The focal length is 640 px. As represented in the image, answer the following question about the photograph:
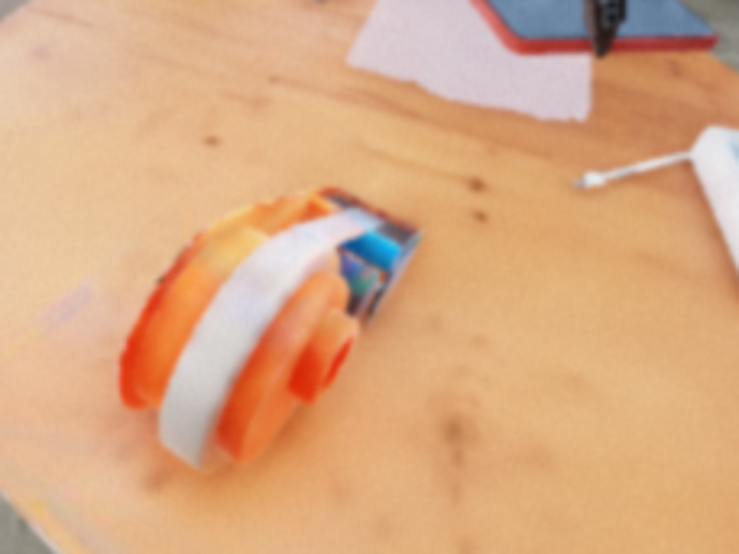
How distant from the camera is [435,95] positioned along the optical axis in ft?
1.599

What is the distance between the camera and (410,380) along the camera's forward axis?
32.7 centimetres

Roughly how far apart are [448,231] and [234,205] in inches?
5.13

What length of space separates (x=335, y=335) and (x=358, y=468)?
2.90 inches

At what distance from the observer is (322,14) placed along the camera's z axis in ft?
1.754

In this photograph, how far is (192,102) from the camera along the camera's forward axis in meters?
0.426

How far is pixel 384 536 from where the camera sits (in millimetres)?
280

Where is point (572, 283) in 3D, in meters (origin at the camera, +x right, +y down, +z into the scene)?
(0.116, 0.000, 0.390)

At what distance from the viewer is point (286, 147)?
16.37 inches

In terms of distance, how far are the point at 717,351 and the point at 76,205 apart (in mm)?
366

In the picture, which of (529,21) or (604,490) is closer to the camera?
(604,490)

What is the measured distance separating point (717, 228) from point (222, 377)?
37.2 centimetres

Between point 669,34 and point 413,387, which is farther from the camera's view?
point 669,34

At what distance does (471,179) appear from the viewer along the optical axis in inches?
16.99

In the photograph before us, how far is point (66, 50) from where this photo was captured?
1.429 ft

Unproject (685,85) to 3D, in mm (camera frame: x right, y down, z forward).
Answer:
(276, -173, 569)

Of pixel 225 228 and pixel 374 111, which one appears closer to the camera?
pixel 225 228

